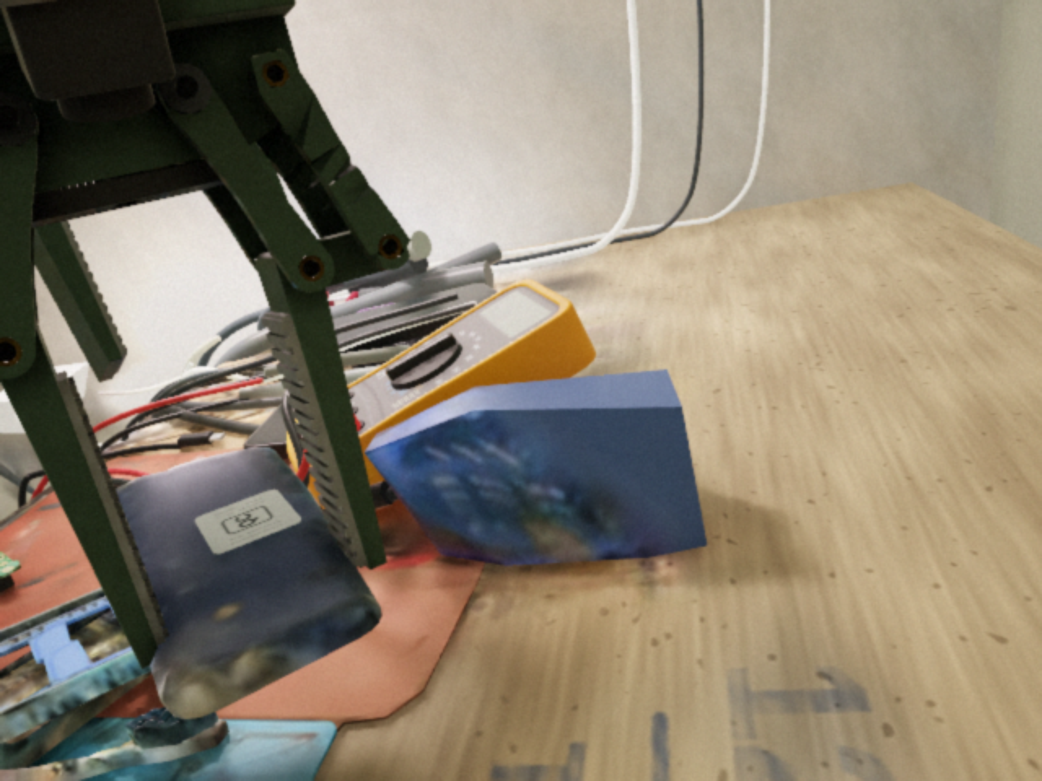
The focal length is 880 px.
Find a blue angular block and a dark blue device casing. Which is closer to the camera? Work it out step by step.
Blue angular block: pixel (471, 474), depth: about 35.1 cm
Dark blue device casing: pixel (194, 532), depth: about 25.0 cm
Compare the depths: 25.0 < 35.1
Closer: dark blue device casing
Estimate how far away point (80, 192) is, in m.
0.186
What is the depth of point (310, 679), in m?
0.302
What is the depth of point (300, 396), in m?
0.216
